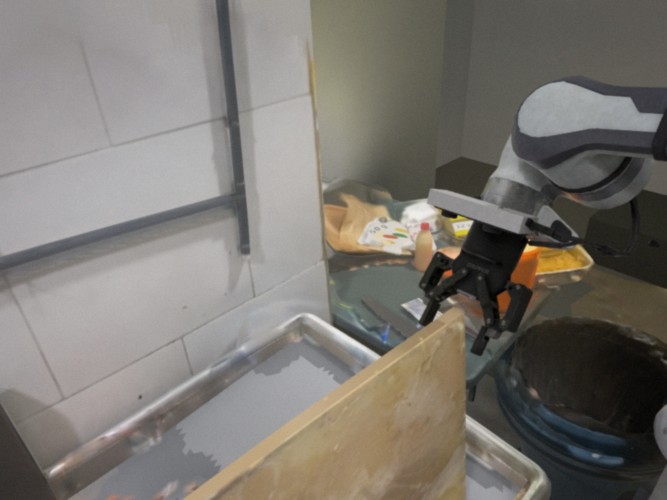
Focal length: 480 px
How far from the camera would you say the long knife at (402, 327) is?
About 1.34 m

Range to the brown sack at (349, 221)?
About 1.76 m

So how far away from us is point (337, 489) in this picture?
About 0.58 m

Depth check: which is nearer the camera, point (556, 379) or point (624, 253)?
Point (624, 253)

If you stretched a string from point (556, 379) straight to point (337, 489), how long would it be?
About 1.29 m

What's the depth of point (580, 452) in this frame?
About 1.19 m

Camera distance of point (448, 196)?
About 0.59 m

Estimate the distance from the camera to point (551, 454).
About 1.24 m

